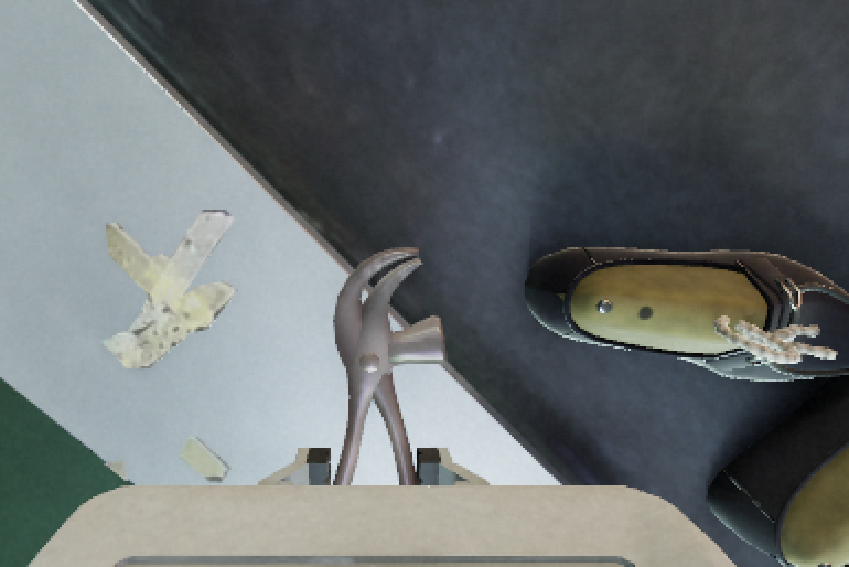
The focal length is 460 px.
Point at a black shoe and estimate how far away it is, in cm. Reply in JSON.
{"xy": [706, 316], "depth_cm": 24.9}
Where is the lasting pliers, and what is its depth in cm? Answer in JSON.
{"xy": [369, 347], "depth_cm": 19.2}
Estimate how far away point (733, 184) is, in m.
0.313
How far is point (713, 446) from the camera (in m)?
0.366
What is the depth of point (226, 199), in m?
0.283
